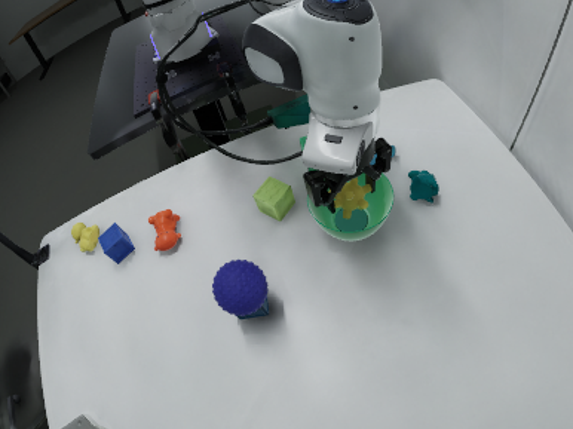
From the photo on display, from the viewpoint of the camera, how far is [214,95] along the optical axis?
0.77 meters

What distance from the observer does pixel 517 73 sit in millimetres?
552

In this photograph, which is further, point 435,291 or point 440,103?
point 440,103

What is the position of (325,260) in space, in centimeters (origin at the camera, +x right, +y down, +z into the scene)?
(7.1, 8.3, 60.7)

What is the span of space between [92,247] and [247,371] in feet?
1.58

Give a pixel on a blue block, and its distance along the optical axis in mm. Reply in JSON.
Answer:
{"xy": [118, 244], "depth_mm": 665}

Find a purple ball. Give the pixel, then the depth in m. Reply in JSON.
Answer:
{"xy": [229, 288], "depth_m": 0.469}

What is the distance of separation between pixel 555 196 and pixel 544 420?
46.1cm

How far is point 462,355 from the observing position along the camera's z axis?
1.524ft

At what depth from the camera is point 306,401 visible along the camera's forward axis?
1.572ft

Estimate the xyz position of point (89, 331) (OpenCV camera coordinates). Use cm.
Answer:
(-43.1, 23.4, 62.0)

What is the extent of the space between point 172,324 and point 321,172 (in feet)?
1.27

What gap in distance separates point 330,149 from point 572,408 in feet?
1.92

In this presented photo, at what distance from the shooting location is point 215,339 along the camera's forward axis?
0.56m

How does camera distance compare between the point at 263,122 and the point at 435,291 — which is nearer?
the point at 263,122

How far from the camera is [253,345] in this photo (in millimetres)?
547

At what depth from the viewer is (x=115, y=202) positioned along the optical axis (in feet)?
2.63

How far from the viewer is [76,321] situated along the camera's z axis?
640 millimetres

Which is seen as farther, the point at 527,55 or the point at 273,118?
the point at 527,55

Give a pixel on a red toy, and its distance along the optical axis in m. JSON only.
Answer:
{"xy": [165, 244], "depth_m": 0.660}
